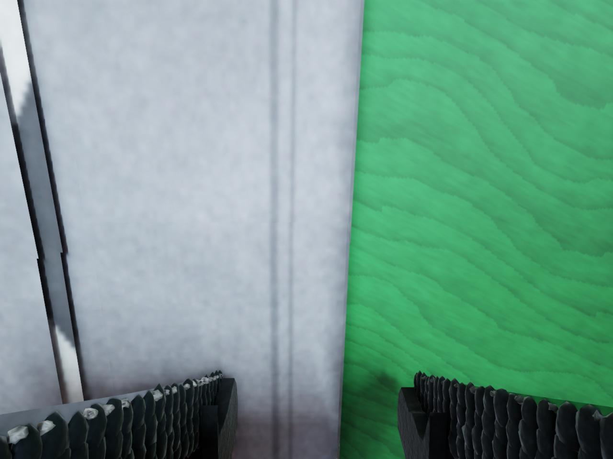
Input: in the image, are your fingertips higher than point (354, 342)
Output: No.
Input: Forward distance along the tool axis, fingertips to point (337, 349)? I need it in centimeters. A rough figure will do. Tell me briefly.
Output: 1cm forward.
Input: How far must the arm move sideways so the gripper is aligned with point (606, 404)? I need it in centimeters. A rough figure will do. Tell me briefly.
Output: 8cm right or so.
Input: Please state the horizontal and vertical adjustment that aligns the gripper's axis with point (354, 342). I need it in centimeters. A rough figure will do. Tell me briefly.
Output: Go 1cm right and 1cm up.
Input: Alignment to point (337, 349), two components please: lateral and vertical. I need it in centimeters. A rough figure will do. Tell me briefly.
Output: The offset is 1cm right and 1cm up.
